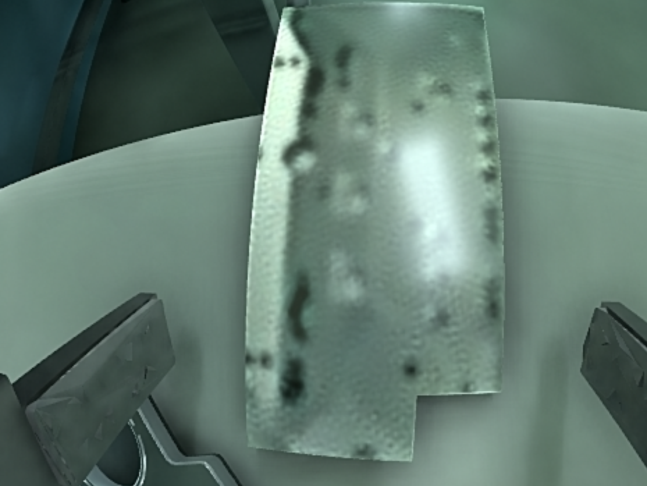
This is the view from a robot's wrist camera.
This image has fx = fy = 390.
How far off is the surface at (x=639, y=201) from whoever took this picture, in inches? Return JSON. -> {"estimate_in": 3.4}
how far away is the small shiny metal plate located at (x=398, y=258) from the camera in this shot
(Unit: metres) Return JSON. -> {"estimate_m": 0.085}
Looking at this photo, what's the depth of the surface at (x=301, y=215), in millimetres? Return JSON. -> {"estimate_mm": 91}
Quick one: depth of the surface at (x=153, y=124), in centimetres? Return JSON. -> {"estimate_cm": 97.7}
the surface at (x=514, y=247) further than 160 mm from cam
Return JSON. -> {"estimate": false}
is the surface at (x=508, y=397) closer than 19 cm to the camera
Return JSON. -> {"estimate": true}
